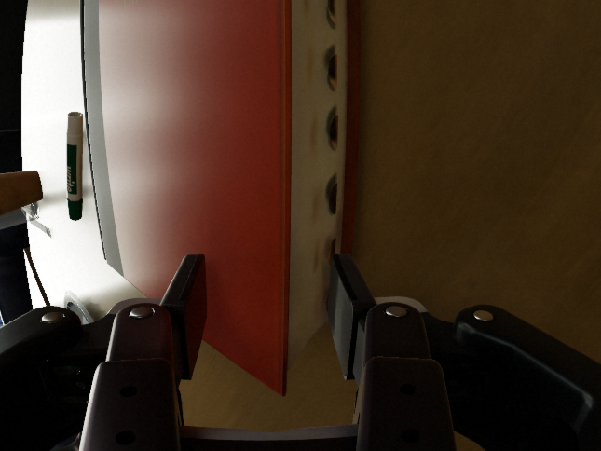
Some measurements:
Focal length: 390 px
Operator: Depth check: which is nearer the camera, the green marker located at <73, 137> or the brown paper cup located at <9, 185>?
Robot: The green marker
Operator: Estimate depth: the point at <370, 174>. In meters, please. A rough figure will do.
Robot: About 0.14 m
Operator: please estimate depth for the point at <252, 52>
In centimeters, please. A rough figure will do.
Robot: About 10 cm
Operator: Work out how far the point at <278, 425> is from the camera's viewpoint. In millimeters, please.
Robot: About 227 mm
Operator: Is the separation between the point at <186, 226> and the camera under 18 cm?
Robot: Yes
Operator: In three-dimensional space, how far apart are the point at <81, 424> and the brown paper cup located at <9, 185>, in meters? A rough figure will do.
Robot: About 0.57 m
